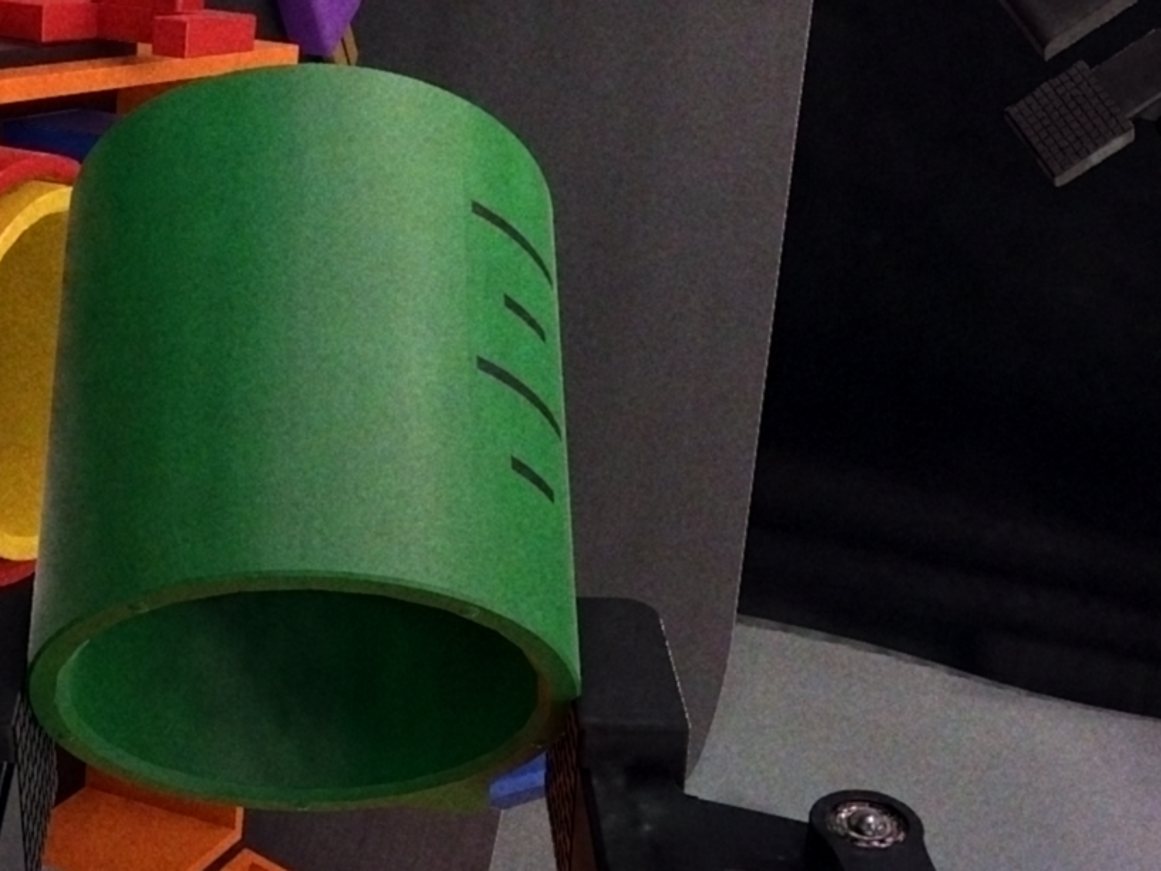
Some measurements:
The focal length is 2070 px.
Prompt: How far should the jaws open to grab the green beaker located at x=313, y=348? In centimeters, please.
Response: 3.8cm

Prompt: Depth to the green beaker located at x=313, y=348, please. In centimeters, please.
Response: 14.1cm

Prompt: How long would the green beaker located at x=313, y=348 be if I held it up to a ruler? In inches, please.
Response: 2.3in

